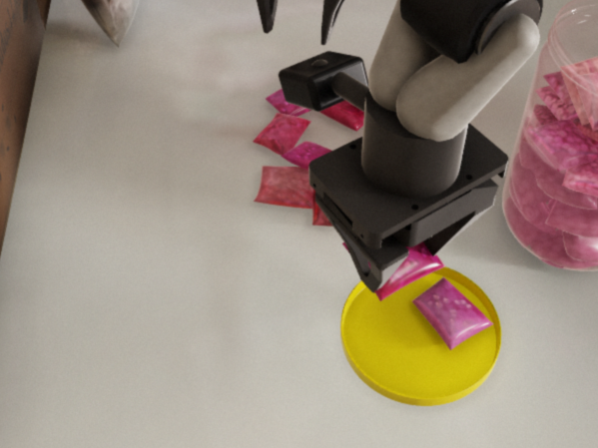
If I'm looking through this camera, how far away is the red packet at <287, 136>? Measure in mm.
Answer:
703 millimetres.
What's the range from the camera to the point at <406, 299>? Measure in mm.
Answer:
604 millimetres.
between the point at <446, 93> and the point at <41, 23> which is further from camera
Answer:
The point at <41, 23>.
does the point at <454, 164> sit further than 300 millimetres away from the lens
Write 1 for yes and 0 for no.
Answer:
1
